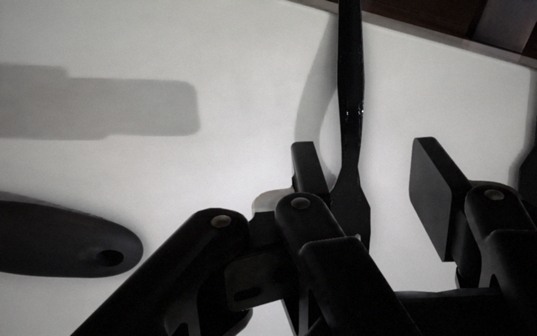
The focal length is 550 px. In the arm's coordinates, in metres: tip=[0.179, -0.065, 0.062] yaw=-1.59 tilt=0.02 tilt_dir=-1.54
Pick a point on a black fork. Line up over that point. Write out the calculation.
Black fork: at (350, 81)
Spot straight below the gripper: (342, 126)
Gap right in the picture ≈ 0.003 m
Gap up in the picture ≈ 0.016 m
Picture right, in the arm's axes = (cos(yaw), sin(yaw)) = (cos(-1.59), sin(-1.59)) = (-0.019, -1.000)
Picture up, in the arm's axes = (-sin(yaw), cos(yaw)) = (1.000, -0.019)
Move = gap right × picture right + gap up × picture up = 0.003 × (-0.019, -1.000) + 0.016 × (1.000, -0.019) = (0.016, -0.003) m
Goal = tip + move = (0.179, -0.065) + (0.016, -0.003) = (0.195, -0.068) m
Distance to move = √(0.016² + (-0.003)²) = 0.016 m
Lined up before the move (within 0.02 m)? 0.016 < 0.02, so yes
